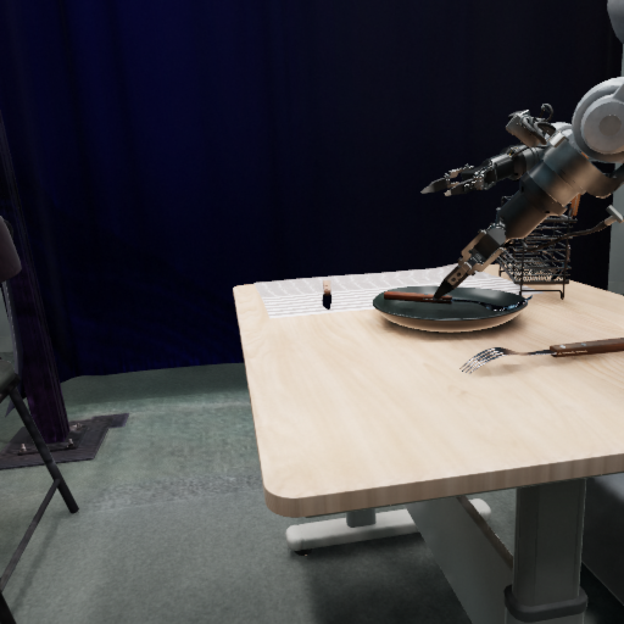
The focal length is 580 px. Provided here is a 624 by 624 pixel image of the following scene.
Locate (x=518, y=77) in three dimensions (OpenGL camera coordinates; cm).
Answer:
(69.7, 79.2, -194.8)

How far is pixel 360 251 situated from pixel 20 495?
4.158 ft

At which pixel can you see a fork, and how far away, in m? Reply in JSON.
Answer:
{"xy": [405, 295], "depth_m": 0.831}

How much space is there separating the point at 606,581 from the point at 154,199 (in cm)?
158.9

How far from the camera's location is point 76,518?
144.5 cm

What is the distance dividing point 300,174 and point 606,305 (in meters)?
1.253

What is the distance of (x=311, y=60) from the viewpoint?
1834 millimetres

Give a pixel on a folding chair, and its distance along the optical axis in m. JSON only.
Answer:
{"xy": [60, 483], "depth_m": 1.439}

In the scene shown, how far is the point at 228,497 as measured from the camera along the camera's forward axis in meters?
1.501

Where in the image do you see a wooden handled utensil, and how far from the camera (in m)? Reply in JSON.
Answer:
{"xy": [588, 345], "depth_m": 0.633}

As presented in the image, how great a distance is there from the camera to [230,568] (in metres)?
1.230

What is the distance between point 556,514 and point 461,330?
0.302 metres

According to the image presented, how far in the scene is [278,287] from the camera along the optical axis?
1.116m

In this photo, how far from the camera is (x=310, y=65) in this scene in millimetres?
1840

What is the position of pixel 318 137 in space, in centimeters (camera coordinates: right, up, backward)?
(2.2, 57.2, -188.7)

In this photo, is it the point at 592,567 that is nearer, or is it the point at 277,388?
the point at 277,388

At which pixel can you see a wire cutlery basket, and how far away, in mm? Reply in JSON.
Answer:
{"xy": [528, 282], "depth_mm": 893}

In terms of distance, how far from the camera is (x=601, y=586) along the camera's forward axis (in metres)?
1.121

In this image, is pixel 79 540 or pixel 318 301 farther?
pixel 79 540

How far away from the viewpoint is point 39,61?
5.857 ft
